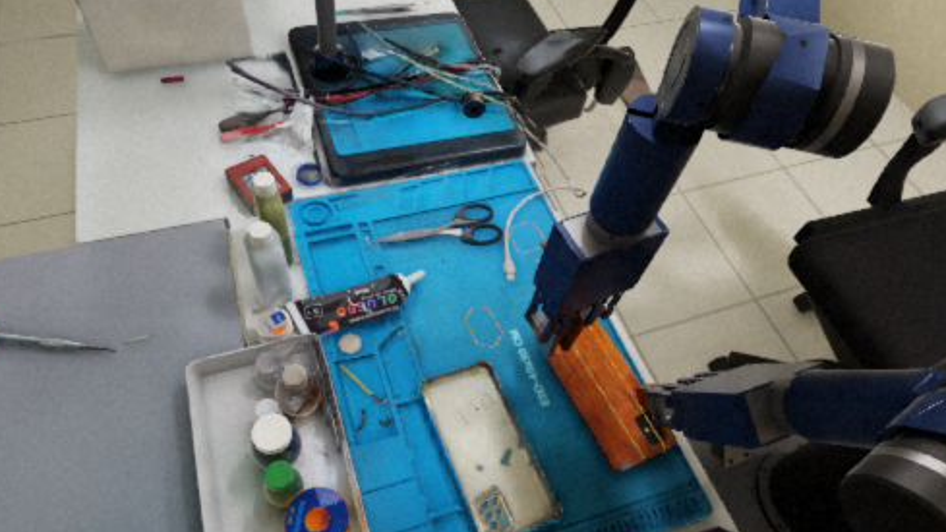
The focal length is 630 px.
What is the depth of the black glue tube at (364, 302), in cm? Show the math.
Actual span ≈ 12.4 cm
Edges: (296, 322), (409, 290)
Apparent span = √((409 − 296)² + (322 − 290)²) = 117 px
Depth = focal length × actual span ÷ apparent span = 630 × 12.4 ÷ 117 = 66.8 cm
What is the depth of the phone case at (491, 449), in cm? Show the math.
Actual span ≈ 8.3 cm
Edges: (448, 467), (526, 435)
Apparent span = √((526 − 448)² + (467 − 435)²) = 84 px
Depth = focal length × actual span ÷ apparent span = 630 × 8.3 ÷ 84 = 62.2 cm
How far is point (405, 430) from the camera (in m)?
0.607
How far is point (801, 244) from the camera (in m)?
1.242
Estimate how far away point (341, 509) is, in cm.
53.3
